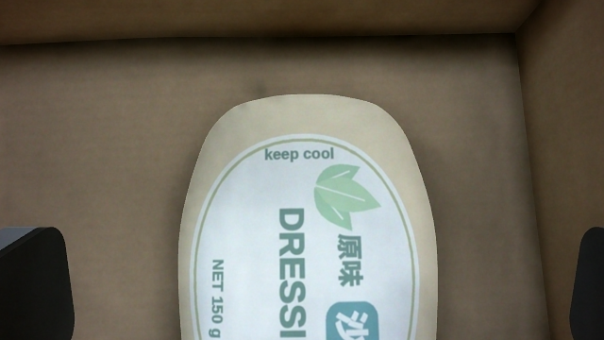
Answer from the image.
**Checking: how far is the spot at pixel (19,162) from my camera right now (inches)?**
6.1in

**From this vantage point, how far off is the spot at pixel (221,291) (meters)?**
0.113m

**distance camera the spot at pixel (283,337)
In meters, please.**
0.108m

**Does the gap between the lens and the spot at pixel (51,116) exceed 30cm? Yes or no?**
no

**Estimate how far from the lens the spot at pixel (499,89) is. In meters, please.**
0.161m

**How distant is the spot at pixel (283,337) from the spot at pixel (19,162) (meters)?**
0.114m

